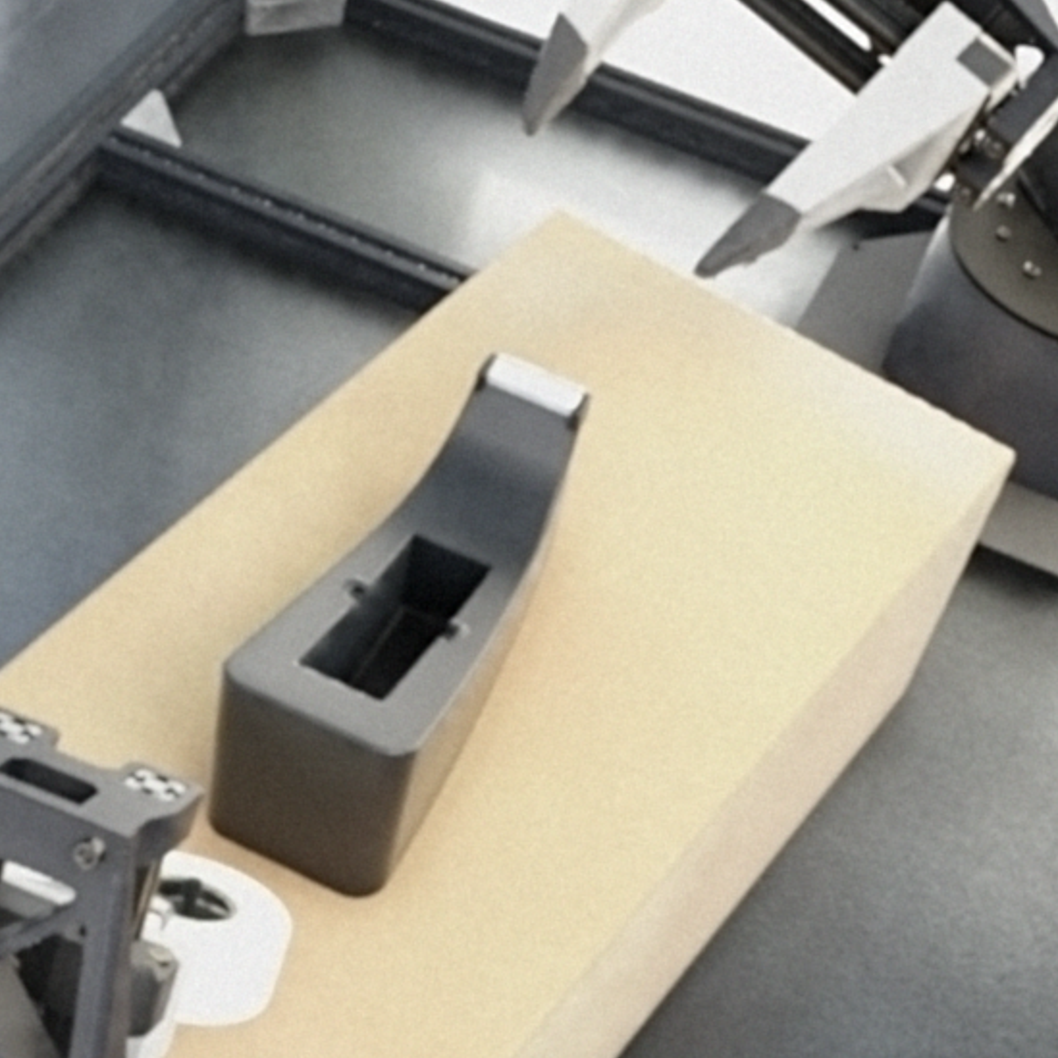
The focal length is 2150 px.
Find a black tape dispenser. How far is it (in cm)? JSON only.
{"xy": [394, 673], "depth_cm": 62.2}
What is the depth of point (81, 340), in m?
0.891
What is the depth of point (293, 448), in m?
0.681
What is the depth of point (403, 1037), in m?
0.549
